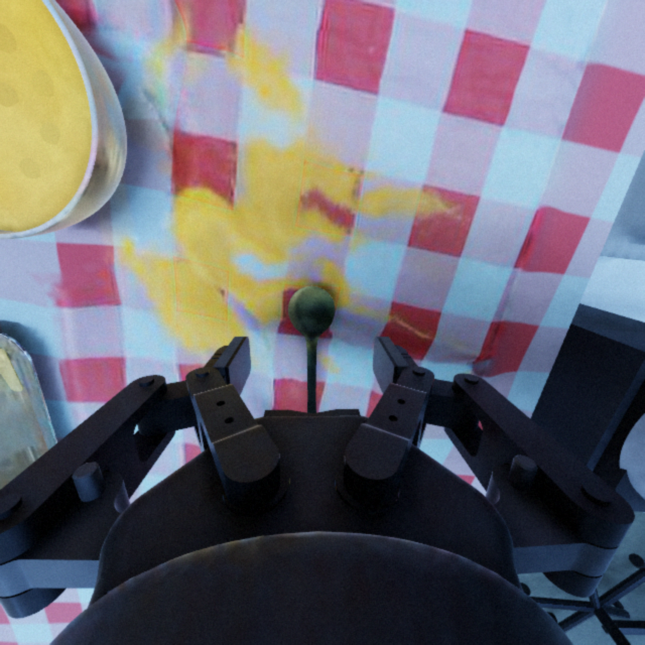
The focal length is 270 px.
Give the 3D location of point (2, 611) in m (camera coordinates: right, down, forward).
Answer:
(-0.372, 0.336, 0.320)

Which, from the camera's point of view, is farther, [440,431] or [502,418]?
[440,431]

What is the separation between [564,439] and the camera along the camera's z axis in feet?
0.97

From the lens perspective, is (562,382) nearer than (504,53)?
No

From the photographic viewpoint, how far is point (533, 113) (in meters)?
0.17

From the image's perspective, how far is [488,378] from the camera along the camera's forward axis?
233mm

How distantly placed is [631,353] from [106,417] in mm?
375

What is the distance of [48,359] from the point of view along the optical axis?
21.6cm

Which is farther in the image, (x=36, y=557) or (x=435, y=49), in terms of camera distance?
(x=435, y=49)

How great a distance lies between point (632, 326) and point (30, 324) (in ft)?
1.95

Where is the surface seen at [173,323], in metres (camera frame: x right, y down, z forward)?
(-0.113, 0.000, 0.209)

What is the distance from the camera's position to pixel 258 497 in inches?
2.21

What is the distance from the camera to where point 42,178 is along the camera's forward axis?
0.445 feet

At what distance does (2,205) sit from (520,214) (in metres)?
0.30

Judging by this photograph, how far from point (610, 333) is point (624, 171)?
0.17 metres

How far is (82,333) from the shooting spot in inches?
8.26

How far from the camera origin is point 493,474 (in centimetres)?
7.5

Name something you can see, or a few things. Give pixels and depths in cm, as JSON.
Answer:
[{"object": "beige bowl", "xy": [88, 202], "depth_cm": 13.7}, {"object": "dark spoon", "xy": [311, 317], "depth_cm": 20.8}]
